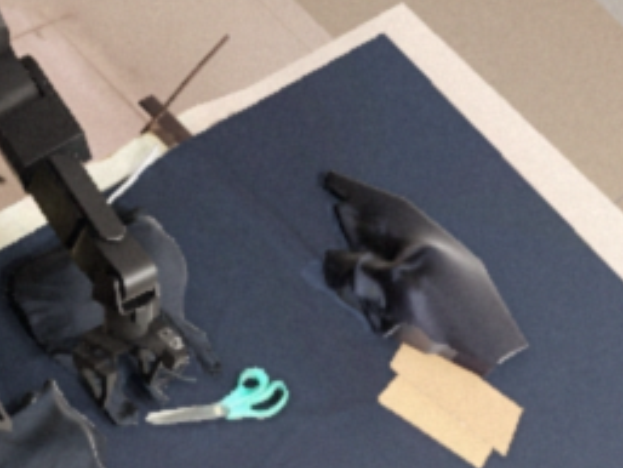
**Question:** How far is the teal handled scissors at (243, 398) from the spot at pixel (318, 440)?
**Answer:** 12 centimetres.

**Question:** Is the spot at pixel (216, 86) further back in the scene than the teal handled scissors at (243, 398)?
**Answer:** Yep.

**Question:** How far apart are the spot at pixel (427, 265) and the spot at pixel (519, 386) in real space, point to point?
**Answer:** 26 centimetres.

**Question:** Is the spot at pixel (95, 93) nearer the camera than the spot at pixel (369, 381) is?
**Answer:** Nope.

